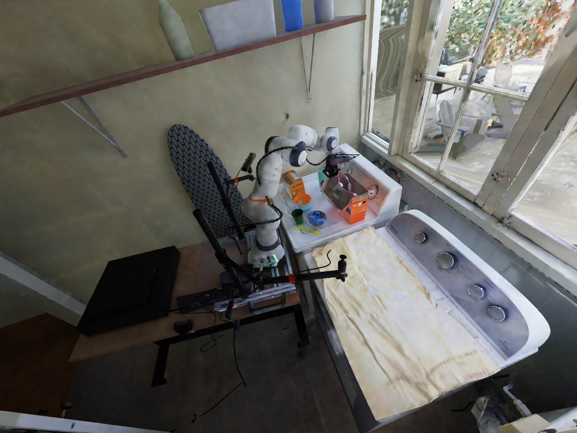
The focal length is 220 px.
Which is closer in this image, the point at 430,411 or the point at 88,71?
the point at 88,71

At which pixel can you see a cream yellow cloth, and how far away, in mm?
(404, 356), 849 mm

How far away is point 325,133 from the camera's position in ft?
4.377

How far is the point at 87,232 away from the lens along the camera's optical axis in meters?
1.653

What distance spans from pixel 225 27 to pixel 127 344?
158.5 centimetres

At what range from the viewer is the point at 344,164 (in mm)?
1664

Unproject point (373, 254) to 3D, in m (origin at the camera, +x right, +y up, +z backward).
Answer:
(0.452, -0.203, -1.193)

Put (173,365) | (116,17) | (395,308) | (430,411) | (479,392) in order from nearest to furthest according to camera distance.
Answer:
(395,308) < (116,17) < (479,392) < (430,411) < (173,365)

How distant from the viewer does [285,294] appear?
3.857 feet

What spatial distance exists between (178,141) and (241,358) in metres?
1.644

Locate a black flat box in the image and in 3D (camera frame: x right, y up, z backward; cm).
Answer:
[124, 317], at (-84.1, -51.8, -114.5)

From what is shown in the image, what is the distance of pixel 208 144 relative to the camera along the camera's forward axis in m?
1.517

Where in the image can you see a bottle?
(174, 42)

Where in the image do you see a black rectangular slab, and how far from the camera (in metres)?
[118,294], 1.227 metres

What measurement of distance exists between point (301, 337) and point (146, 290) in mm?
1097

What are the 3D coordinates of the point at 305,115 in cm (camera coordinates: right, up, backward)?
(11.9, 71.8, -159.6)

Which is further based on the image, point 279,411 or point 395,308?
point 279,411

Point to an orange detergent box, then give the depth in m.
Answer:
[356,213], 1.325 m

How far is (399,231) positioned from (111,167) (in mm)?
1790

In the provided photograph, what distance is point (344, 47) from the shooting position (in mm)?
1401

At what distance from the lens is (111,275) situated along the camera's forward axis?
1357mm

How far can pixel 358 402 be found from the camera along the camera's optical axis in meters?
1.016
